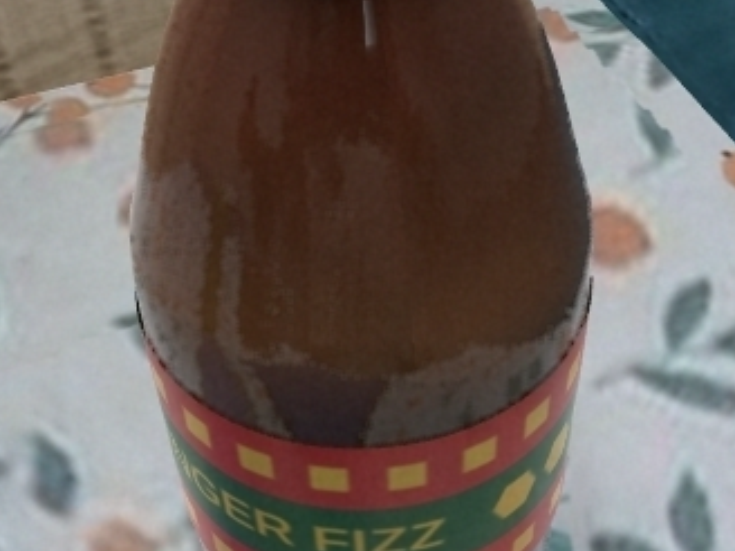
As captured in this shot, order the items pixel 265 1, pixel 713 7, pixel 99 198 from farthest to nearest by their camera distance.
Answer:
1. pixel 713 7
2. pixel 99 198
3. pixel 265 1

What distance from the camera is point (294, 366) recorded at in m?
0.142

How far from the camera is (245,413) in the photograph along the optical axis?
0.494ft

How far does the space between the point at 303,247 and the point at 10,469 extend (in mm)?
247

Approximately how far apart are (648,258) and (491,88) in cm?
28.6

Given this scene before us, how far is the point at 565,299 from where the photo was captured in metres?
0.151

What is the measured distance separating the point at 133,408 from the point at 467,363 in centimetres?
24.0

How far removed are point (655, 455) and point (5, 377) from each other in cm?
20.0

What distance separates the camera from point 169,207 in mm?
143

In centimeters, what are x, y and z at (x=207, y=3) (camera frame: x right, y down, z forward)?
(-1.7, -2.9, 13.1)

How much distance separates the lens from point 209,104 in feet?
0.435

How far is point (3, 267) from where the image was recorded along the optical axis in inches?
16.26

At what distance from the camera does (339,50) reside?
0.410ft

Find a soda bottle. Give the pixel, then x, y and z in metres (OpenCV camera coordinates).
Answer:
(301, 200), at (-0.007, -0.008, 0.131)

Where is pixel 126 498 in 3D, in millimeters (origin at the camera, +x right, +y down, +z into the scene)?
(-69, 64, 345)

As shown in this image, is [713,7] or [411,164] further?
[713,7]

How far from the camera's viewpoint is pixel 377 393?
143 millimetres

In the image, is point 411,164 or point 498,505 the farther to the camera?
point 498,505
